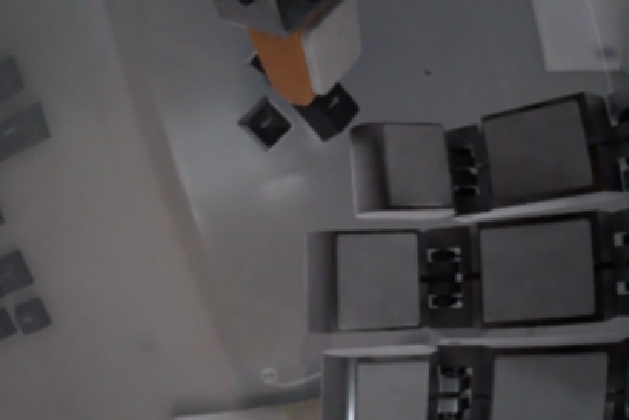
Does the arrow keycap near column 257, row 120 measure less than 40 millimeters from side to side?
Yes.

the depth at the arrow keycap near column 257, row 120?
Approx. 16.0 centimeters.

